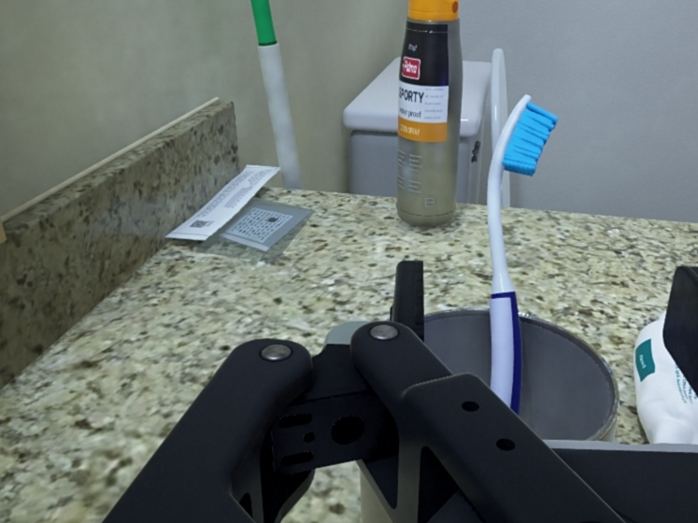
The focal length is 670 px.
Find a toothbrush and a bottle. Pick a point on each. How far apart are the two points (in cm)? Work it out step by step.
Toothbrush: at (519, 147), depth ≈ 24.7 cm
Bottle: at (432, 63), depth ≈ 51.7 cm
Gap across the image ≈ 11.3 cm
Depth gap = 51.7 − 24.7 = 27.0 cm
Distance = √(gap across the image² + depth gap²) = √(11.3² + 27.0²) = 29.3 cm
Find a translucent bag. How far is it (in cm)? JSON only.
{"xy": [261, 222], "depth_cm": 56.4}
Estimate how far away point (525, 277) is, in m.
0.51
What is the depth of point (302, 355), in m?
0.11
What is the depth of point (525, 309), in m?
0.46
